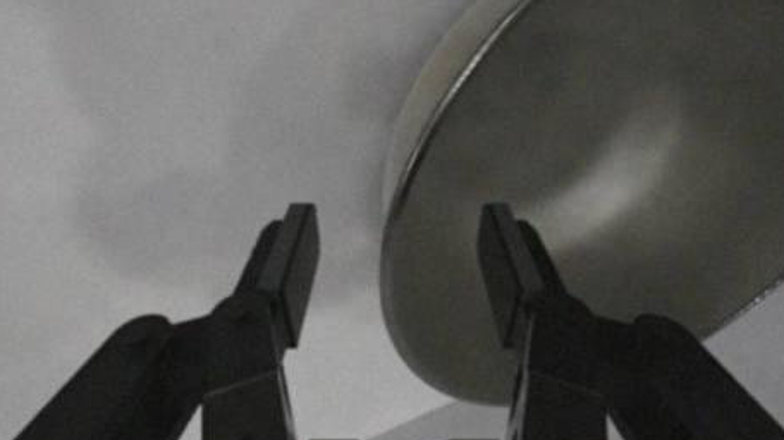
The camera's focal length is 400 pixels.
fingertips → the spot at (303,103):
8.6 cm
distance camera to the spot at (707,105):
21.0 cm
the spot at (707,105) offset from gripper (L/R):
Right 16.4 cm
